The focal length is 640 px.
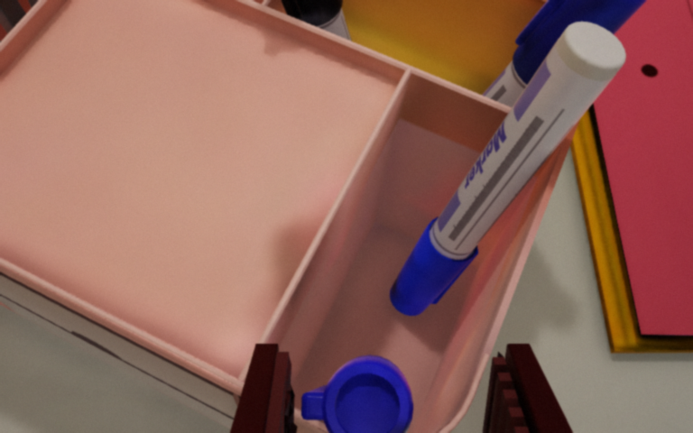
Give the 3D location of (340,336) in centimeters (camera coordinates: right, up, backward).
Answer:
(-0.2, -4.4, -23.5)

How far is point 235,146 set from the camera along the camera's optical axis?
0.17 m

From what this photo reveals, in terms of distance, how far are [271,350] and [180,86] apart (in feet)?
0.31

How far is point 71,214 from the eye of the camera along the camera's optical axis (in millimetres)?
160

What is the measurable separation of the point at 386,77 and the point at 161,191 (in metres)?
0.07

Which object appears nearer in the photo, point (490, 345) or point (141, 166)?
point (490, 345)

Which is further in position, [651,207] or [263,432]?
[651,207]

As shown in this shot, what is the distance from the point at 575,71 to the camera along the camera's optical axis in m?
0.14

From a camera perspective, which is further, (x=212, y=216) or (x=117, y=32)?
(x=117, y=32)

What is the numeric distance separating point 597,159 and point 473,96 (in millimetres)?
120

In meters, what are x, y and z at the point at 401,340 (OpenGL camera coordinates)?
(0.020, -0.046, -0.235)

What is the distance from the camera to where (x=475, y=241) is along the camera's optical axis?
192 mm

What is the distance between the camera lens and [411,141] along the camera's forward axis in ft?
0.65

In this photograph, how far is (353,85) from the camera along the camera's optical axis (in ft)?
0.59

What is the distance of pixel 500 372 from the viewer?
0.358ft

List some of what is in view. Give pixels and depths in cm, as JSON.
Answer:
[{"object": "blue capped white marker", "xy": [549, 116], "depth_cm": 14.7}]

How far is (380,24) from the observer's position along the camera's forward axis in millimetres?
222

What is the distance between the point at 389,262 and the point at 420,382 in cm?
4.7
